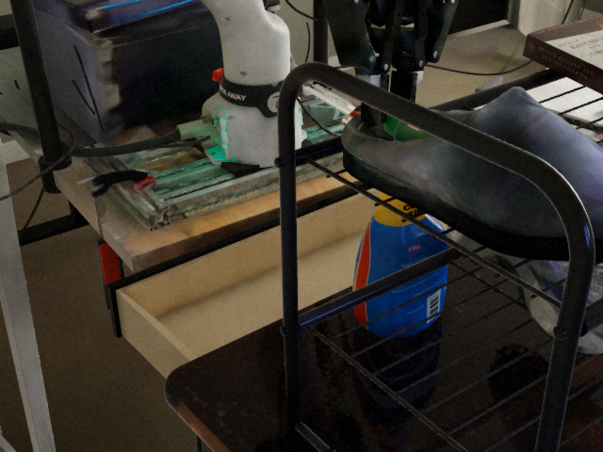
- the black metal shoe rack at <424, 119> range from camera: 0.6 meters
- the surface at <118, 308> range from camera: 1.2 meters
- the surface at <131, 151> range from camera: 1.5 meters
- the surface at <258, 137> range from camera: 1.4 meters
- the surface at <134, 291> range from camera: 1.2 meters
- the surface at <149, 328> range from camera: 1.1 meters
- estimated 3D distance, the black metal shoe rack at <424, 119> to the surface at <53, 320>: 2.0 meters
